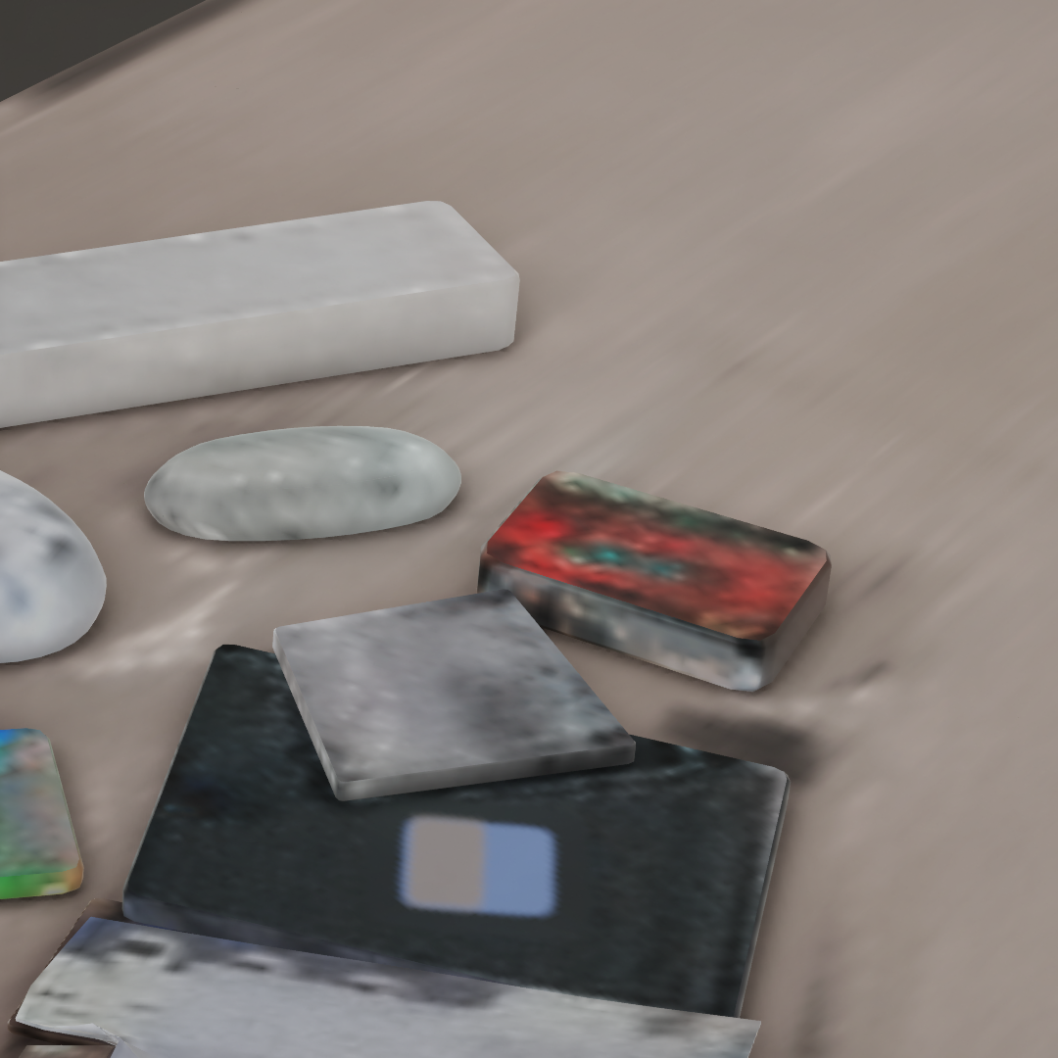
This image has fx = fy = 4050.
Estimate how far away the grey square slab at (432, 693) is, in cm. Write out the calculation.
Physical span ~ 9.2 cm
Edges: (299, 711), (579, 674)
Apparent span = sqrt((579 - 299)**2 + (711 - 674)**2) = 282 px
Depth = focal length * physical span / apparent span = 4050 * 9.2 / 282 = 132.1 cm
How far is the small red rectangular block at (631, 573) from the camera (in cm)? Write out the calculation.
Physical span ~ 11.0 cm
Edges: (492, 533), (810, 626)
Apparent span = sqrt((810 - 492)**2 + (626 - 533)**2) = 331 px
Depth = focal length * physical span / apparent span = 4050 * 11.0 / 331 = 134.6 cm
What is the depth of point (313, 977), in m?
1.140
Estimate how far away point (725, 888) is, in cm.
120.2
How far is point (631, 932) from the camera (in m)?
1.178
